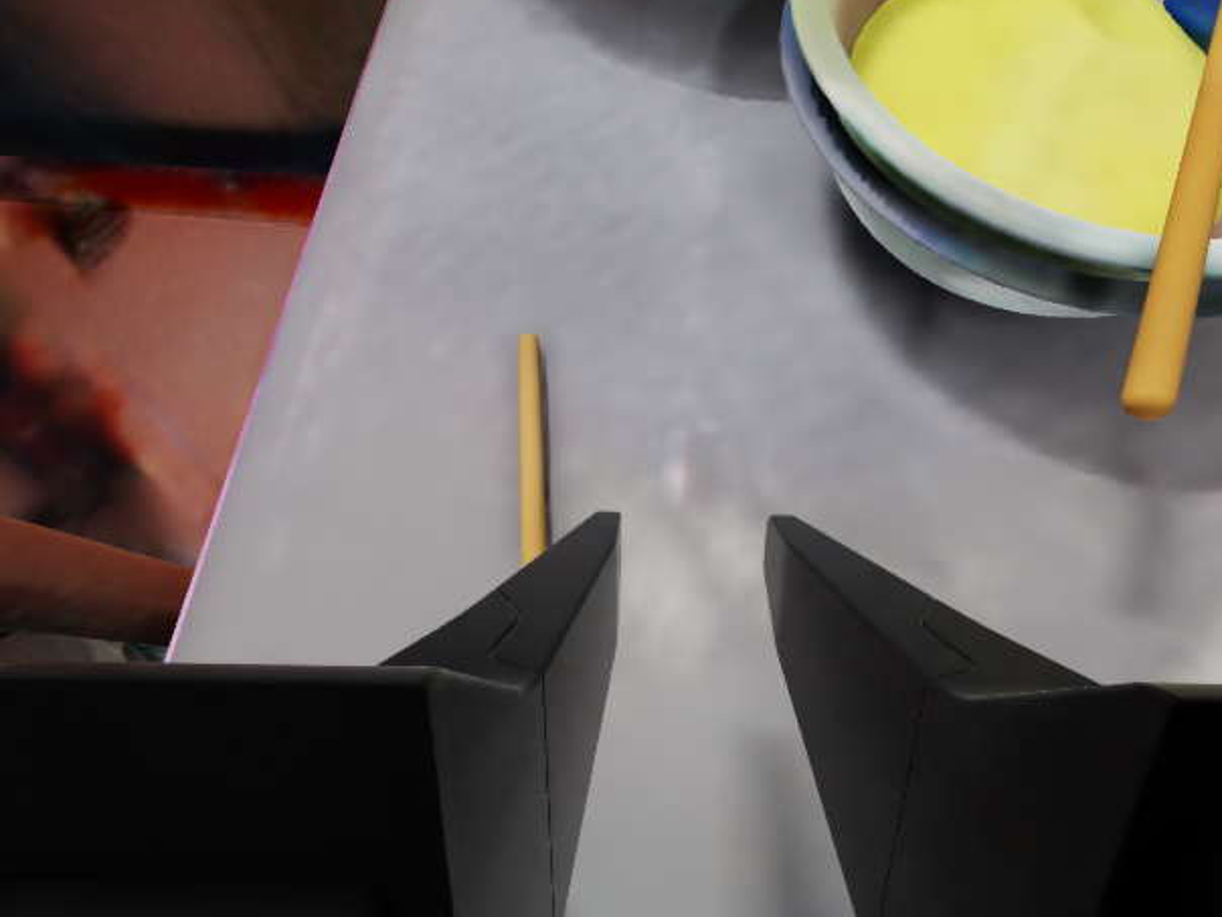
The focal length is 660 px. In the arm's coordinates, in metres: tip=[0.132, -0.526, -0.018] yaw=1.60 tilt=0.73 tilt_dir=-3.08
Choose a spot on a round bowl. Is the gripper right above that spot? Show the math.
Round bowl: pixel (921, 254)
Where the gripper would land: (681, 601)
Error right in the picture ≈ 0.065 m
Error up in the picture ≈ 0.090 m
Picture right, in the arm's axes = (cos(yaw), sin(yaw)) = (cos(1.60), sin(1.60)) = (-0.029, 1.000)
Picture up, in the arm's axes = (-sin(yaw), cos(yaw)) = (-1.000, -0.029)
Move = error right * picture right + error up * picture up = 0.065 * (-0.029, 1.000) + 0.090 * (-1.000, -0.029) = (-0.092, 0.062) m
Target = tip + move = (0.132, -0.526) + (-0.092, 0.062) = (0.040, -0.464) m
Length of the move = sqrt((-0.092)^2 + 0.062^2) = 0.111 m
Lined up (within 0.02 m)? 0.111 >= 0.02, so no
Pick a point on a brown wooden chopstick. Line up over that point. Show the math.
Brown wooden chopstick: pixel (531, 460)
Where the gripper would land: (681, 601)
Error right in the picture ≈ -0.043 m
Error up in the picture ≈ 0.037 m
Picture right, in the arm's axes = (cos(yaw), sin(yaw)) = (cos(1.60), sin(1.60)) = (-0.029, 1.000)
Picture up, in the arm's axes = (-sin(yaw), cos(yaw)) = (-1.000, -0.029)
Move = error right * picture right + error up * picture up = -0.043 * (-0.029, 1.000) + 0.037 * (-1.000, -0.029) = (-0.036, -0.044) m
Target = tip + move = (0.132, -0.526) + (-0.036, -0.044) = (0.096, -0.570) m
Length of the move = sqrt((-0.036)^2 + (-0.044)^2) = 0.057 m
Already lined up (within 0.02 m)? 0.057 >= 0.02, so no
